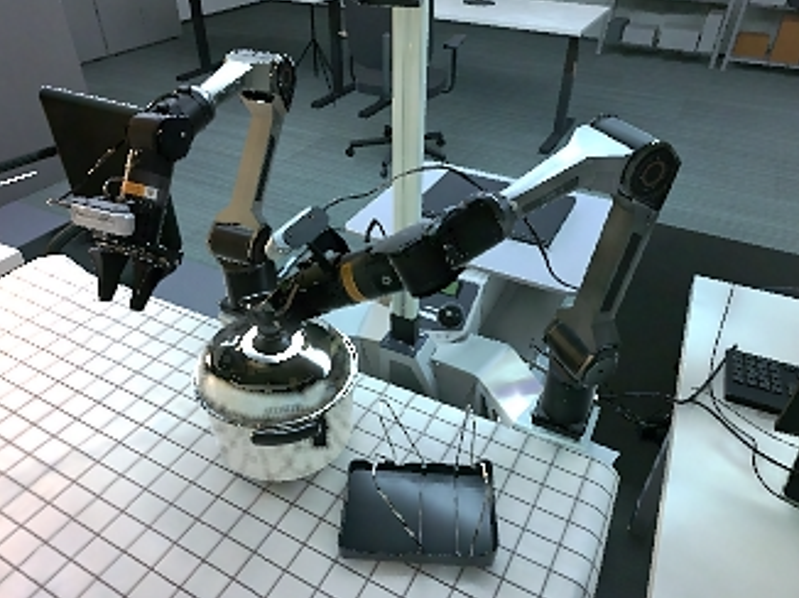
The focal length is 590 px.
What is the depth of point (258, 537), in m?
0.750
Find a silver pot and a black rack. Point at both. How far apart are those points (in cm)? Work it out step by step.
Silver pot: pixel (275, 457), depth ≈ 77.6 cm
Black rack: pixel (442, 501), depth ≈ 79.4 cm
Offset across the image ≈ 23.0 cm
Depth offset = 79.4 - 77.6 = 1.8 cm
Distance = √(offset across the image² + depth offset²) = √(23.0² + 1.8²) = 23.1 cm
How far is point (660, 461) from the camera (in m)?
1.417
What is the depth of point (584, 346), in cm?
78.5
